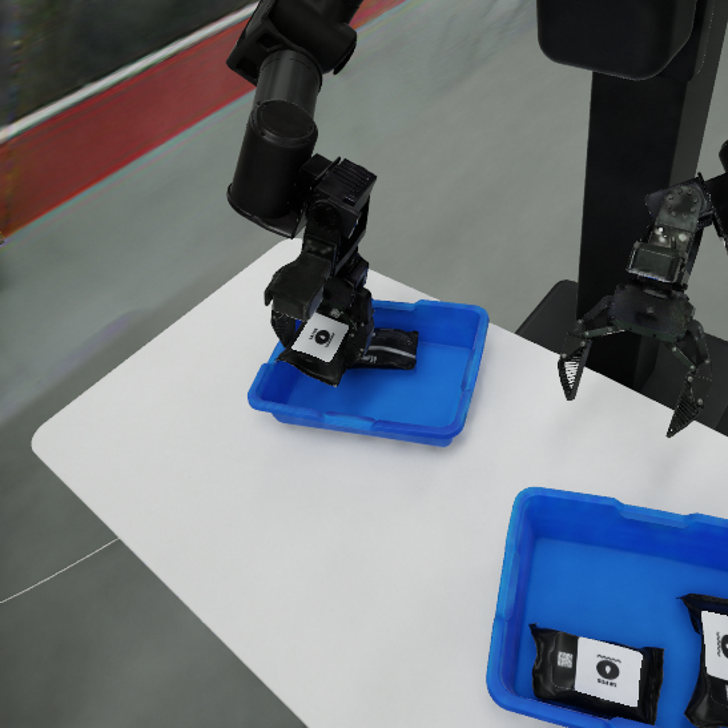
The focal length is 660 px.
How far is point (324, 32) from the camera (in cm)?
85.3
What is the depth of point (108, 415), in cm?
104.6
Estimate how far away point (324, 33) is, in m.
0.85
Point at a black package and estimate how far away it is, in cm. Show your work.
Location: (628, 691)
Edges: (533, 662), (661, 688)
Apparent size = √((661 - 533)² + (688 - 662)²) = 131 px
Actual size ≈ 13.2 cm
Depth = focal length × actual size / apparent size = 660 × 13.2 / 131 = 66.5 cm
